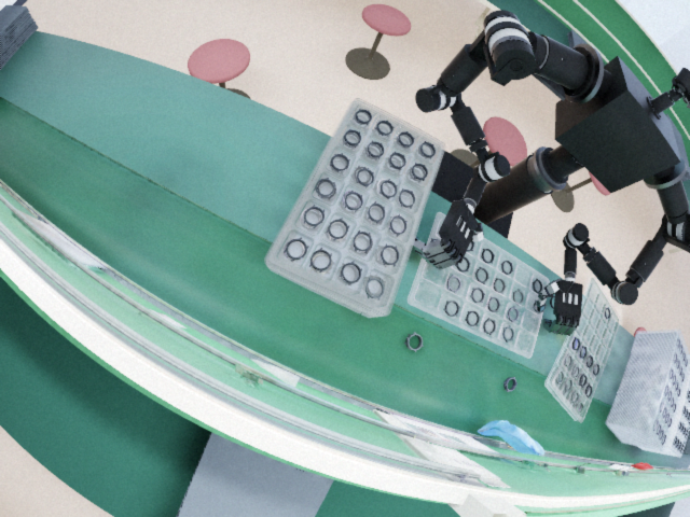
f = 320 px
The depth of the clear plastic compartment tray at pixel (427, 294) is 96.0 cm.
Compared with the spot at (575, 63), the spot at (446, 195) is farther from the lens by 97.7 cm.
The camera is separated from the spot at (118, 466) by 64.5 cm.
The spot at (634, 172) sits 62.5 cm from the camera.
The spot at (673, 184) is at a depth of 54.6 cm.
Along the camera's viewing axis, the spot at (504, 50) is 49.2 cm out.
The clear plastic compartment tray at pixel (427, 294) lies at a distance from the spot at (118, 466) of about 112.2 cm.
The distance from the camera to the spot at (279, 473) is 64.2 cm.
